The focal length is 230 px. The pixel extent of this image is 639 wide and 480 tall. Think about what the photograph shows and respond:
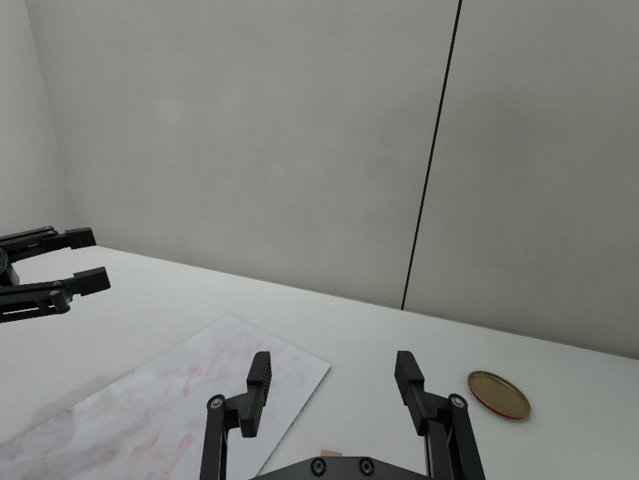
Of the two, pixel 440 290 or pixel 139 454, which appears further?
pixel 440 290

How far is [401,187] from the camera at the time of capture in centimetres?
43.3

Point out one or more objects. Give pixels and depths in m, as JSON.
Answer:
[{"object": "gold round lid", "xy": [504, 396], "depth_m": 0.302}]

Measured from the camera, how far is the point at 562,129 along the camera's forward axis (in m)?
0.35

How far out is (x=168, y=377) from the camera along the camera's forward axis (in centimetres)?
29.4

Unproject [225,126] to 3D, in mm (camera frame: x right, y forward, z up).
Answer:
(-207, 506, 249)

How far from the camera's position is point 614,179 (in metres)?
0.34

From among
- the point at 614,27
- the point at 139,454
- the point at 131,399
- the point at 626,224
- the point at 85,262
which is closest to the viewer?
the point at 139,454

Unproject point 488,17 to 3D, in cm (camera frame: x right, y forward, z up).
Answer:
(25.0, 34.1, 32.9)

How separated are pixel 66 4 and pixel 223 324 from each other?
84.1 centimetres

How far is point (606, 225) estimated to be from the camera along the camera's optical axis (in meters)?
0.36

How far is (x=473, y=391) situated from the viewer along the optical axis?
0.31 metres

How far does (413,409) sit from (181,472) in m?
0.23

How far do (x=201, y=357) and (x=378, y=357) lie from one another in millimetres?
259

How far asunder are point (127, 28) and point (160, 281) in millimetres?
571

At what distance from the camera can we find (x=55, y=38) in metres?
0.58

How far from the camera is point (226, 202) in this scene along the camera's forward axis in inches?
21.80

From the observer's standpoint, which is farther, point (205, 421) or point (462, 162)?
point (462, 162)
